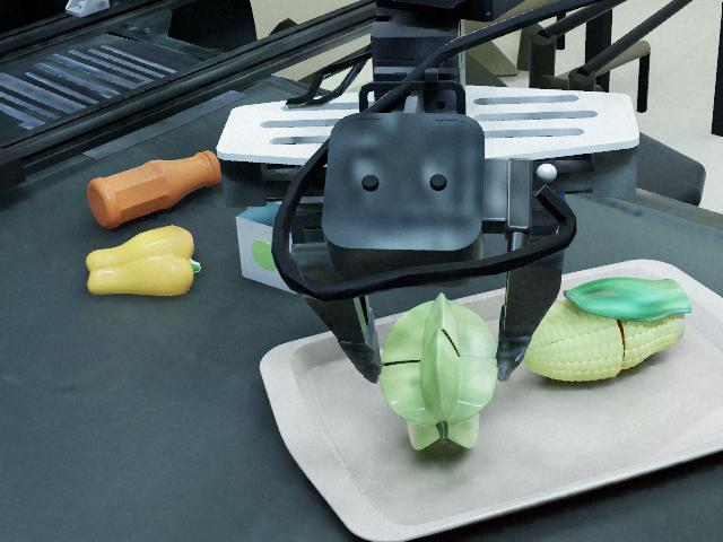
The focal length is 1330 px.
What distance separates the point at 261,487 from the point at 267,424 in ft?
0.14

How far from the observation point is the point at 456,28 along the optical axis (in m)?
0.43

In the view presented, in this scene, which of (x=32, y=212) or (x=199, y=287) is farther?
(x=32, y=212)

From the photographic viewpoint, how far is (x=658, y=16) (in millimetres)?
2061

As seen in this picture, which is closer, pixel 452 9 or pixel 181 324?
pixel 452 9

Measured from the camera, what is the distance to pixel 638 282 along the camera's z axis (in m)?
0.58

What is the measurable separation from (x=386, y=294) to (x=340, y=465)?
6.12 inches

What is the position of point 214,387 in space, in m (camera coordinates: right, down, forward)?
(-0.067, 0.053, 0.606)

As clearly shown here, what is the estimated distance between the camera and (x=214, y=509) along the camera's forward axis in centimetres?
53.2

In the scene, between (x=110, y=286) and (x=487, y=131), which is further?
(x=110, y=286)

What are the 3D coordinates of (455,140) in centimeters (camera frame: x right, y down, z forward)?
(2.8, -3.9, 39.8)

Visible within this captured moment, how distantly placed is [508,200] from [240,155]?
0.12m

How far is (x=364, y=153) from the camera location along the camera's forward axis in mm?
399

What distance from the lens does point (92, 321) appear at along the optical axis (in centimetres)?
66.2

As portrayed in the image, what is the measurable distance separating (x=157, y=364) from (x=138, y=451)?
66 mm

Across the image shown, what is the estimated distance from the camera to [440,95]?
43.6cm

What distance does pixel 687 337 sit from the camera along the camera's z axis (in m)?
0.62
